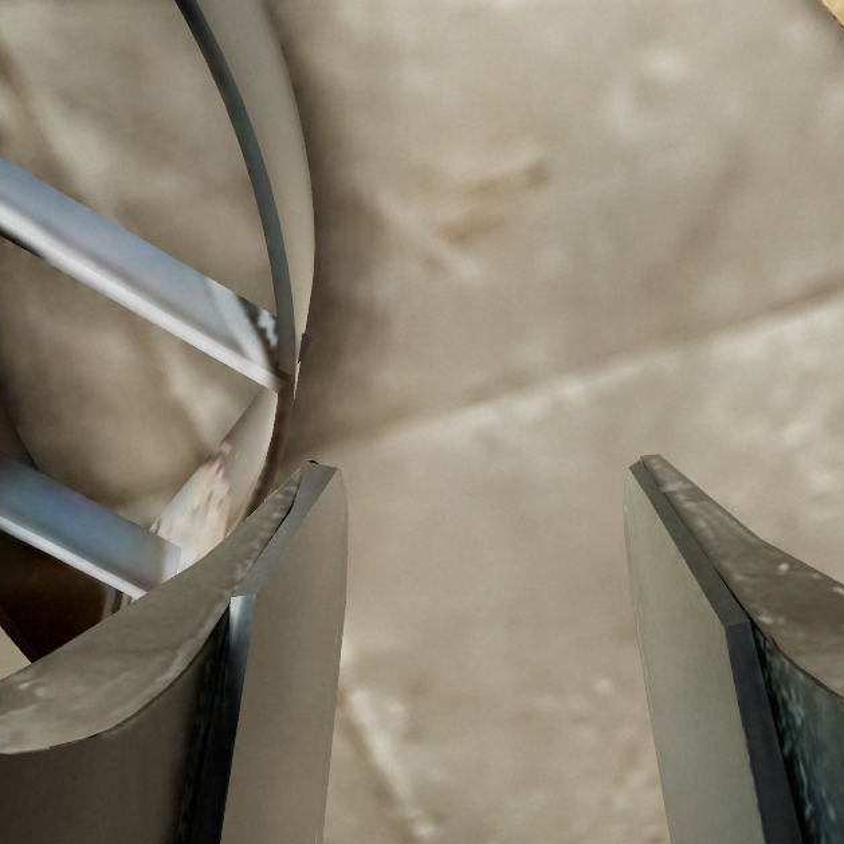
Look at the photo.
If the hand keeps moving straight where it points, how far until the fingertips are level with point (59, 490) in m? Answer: 0.024m
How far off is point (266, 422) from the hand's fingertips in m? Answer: 0.062m
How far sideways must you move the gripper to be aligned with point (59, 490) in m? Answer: 0.074m to the left
